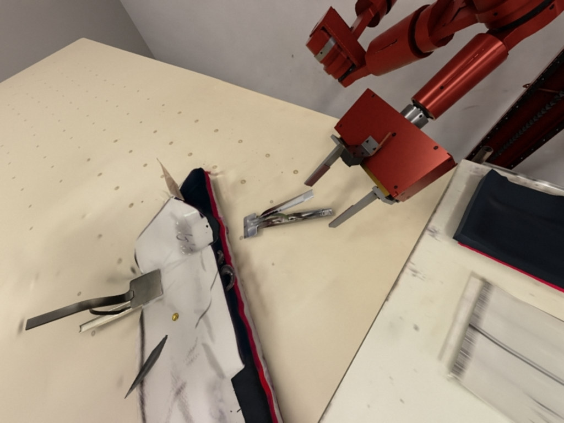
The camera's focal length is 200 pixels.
What distance separates the silver clamp at (x=252, y=221) from the camera? Report lengths in cm.
42.0 centimeters.

Relative to the camera, is the dark fabric strip at (x=509, y=222) nearer than the point at (x=421, y=121)? Write 1 for yes and 0 for no.
0

From the camera, how far is the point at (x=119, y=301)? Report lengths in cm.
34.0 centimeters.

Estimate the true distance between the metal clamp at (x=150, y=286) and the dark fabric strip at (x=509, y=222). Report lengths in cm.
62.3 centimeters.

I wonder if the point at (x=493, y=139) is further away from the camera than the metal clamp at (x=150, y=286). Write 1 for yes and 0 for no.
1

